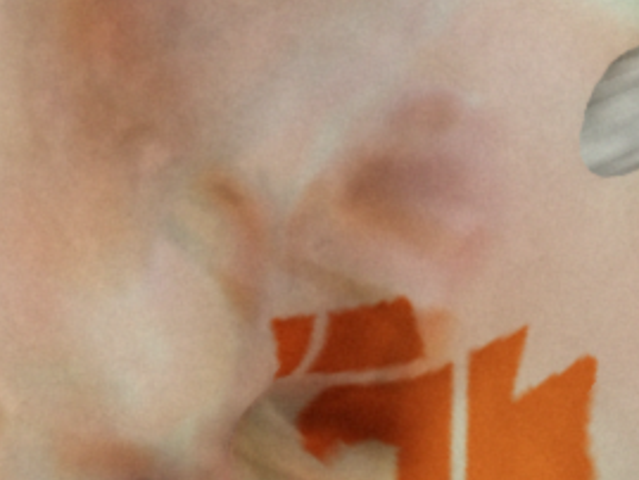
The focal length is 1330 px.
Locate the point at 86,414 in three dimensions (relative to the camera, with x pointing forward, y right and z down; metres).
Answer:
(0.158, -0.028, 0.021)

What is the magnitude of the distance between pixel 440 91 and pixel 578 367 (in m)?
0.034

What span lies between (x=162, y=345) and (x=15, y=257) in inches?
0.78

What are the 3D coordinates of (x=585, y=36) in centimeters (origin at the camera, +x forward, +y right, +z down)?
(14.3, 2.8, -2.1)

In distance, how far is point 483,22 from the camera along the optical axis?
0.446ft

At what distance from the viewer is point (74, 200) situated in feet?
0.486

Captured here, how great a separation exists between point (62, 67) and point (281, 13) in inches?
1.09

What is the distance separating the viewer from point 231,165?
0.144 metres

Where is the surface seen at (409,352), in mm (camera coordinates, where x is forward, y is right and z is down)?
(138, 9, 12)

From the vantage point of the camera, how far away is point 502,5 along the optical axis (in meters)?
0.136

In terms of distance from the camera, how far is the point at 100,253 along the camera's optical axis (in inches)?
5.90

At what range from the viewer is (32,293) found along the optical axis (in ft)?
0.498

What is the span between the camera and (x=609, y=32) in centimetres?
14.6

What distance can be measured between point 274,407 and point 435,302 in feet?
0.078

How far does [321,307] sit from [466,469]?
2.3 cm

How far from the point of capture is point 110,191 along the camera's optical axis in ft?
0.486

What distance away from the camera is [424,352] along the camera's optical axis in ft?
0.455
